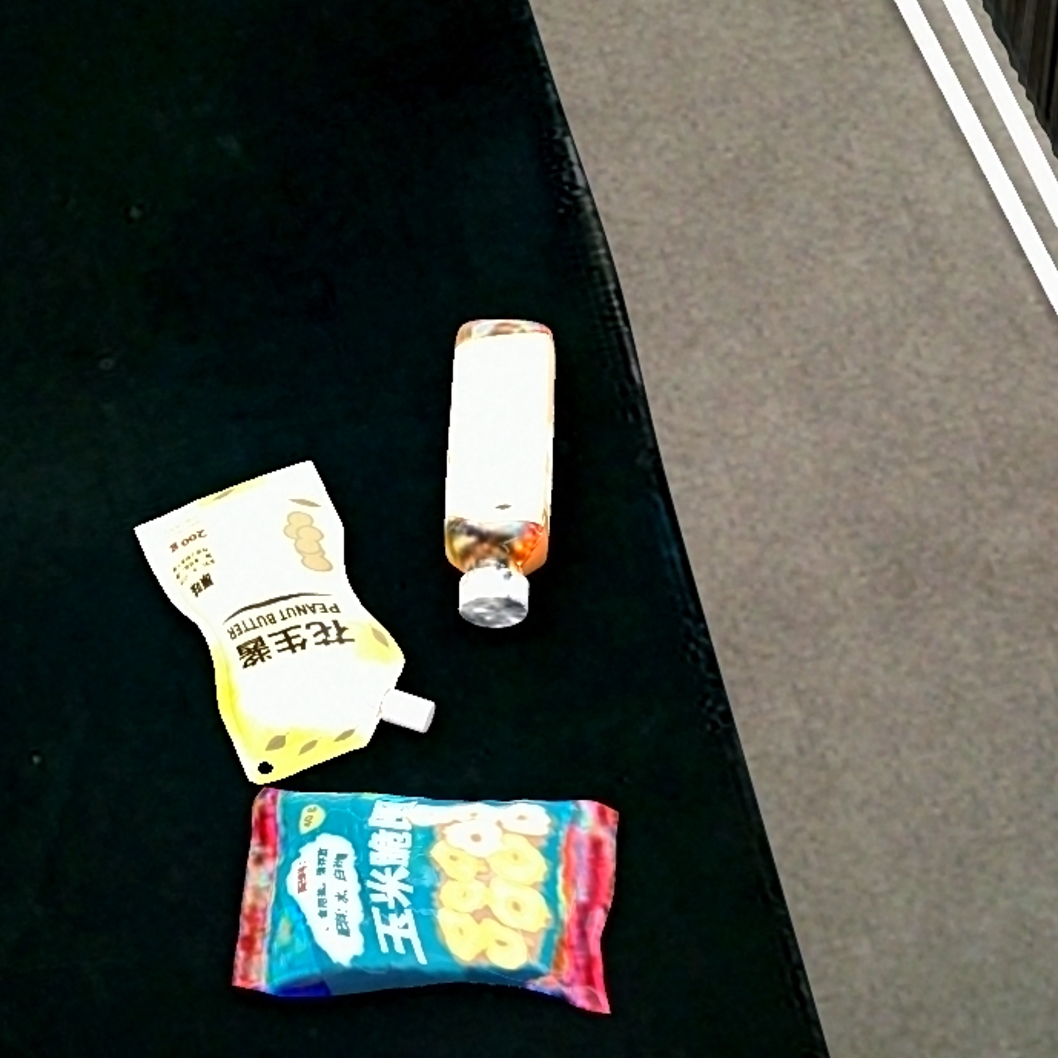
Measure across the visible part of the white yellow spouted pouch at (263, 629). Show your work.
Physical size ≈ 9.0 cm
Opposite edges: (212, 654), (351, 589)
Apparent size = sqrt((351 - 212)^2 + (654 - 589)^2) = 153 px
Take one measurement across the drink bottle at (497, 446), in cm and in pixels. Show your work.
Physical size ≈ 6.0 cm
Opposite edges: (448, 444), (552, 449)
Apparent size = sqrt((552 - 448)^2 + (449 - 444)^2) = 104 px
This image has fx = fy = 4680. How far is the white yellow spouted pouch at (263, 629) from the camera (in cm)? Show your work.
Depth = focal length * physical size / apparent size = 4680 * 9.0 / 153 = 275.3 cm
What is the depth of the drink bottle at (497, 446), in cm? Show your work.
Depth = focal length * physical size / apparent size = 4680 * 6.0 / 104 = 270.0 cm
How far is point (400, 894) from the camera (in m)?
2.589
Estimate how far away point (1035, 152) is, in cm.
360.1
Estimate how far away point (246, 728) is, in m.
2.672
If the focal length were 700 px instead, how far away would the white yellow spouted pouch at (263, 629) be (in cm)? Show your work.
Depth = focal length * physical size / apparent size = 700 * 9.0 / 153 = 41.2 cm
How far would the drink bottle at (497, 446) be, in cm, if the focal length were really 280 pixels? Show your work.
Depth = focal length * physical size / apparent size = 280 * 6.0 / 104 = 16.2 cm
